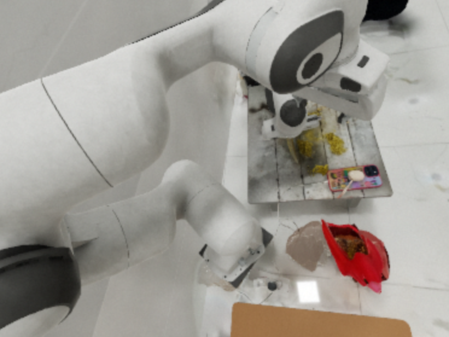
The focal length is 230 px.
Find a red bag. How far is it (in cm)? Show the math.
Pixel: (343, 240)
Endpoints: (324, 236), (389, 272)
Span in the image = sqrt((389 - 324)**2 + (272 - 236)**2) = 74 px
True span ~ 25.3 cm
Distance = focal length * true span / span in the image = 230 * 25.3 / 74 = 78.6 cm
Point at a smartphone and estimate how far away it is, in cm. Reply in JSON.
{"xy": [336, 176], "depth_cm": 79.7}
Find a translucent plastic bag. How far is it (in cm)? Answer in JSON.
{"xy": [302, 248], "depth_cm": 86.1}
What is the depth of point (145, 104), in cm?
20.1
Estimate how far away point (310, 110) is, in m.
0.956
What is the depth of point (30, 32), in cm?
39.4
